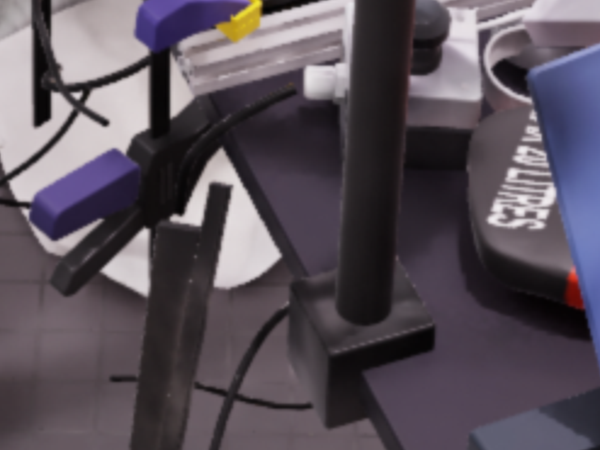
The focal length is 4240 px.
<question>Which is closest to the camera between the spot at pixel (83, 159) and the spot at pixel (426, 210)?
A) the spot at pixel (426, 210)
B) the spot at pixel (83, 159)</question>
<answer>A</answer>
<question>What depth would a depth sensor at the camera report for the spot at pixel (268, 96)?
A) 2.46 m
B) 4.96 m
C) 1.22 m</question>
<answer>A</answer>
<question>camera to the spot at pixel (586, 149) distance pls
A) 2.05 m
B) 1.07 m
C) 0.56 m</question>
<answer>A</answer>
